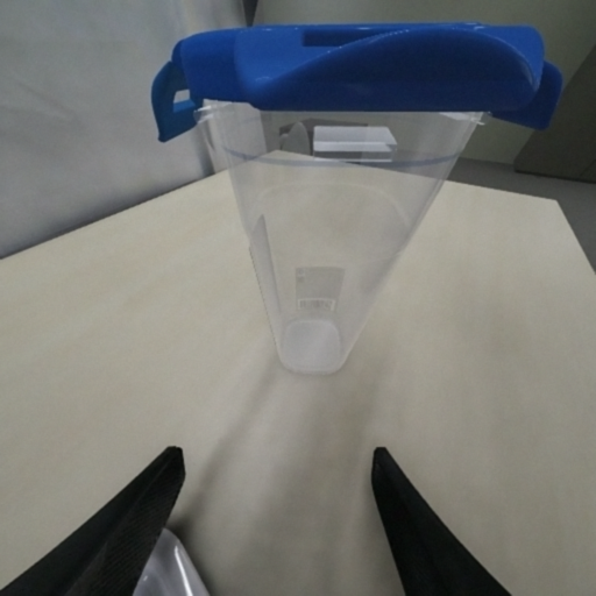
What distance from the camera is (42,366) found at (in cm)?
17.3

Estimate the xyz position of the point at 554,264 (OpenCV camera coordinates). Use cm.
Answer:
(33.9, -4.4, 26.0)

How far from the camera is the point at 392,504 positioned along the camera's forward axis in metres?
0.08

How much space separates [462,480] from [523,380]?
104 mm

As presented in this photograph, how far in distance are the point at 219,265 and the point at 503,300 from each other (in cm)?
33.9

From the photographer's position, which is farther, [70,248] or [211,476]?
[70,248]

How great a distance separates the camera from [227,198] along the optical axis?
0.39 m

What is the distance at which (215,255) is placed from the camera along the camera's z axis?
0.27m

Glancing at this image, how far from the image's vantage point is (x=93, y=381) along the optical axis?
165 millimetres

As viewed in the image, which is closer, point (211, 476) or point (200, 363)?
point (211, 476)

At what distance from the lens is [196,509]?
11.7 cm

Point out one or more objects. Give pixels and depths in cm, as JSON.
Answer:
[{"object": "blue lid", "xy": [456, 62], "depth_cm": 1.3}]

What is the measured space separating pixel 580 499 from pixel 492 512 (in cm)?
5.6

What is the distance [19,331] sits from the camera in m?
0.20

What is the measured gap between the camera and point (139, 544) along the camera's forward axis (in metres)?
0.08

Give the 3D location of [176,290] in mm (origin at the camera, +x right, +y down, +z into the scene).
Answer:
(-143, -9, 232)

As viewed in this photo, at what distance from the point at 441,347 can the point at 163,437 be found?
0.24m

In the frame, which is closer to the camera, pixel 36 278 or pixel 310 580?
pixel 310 580
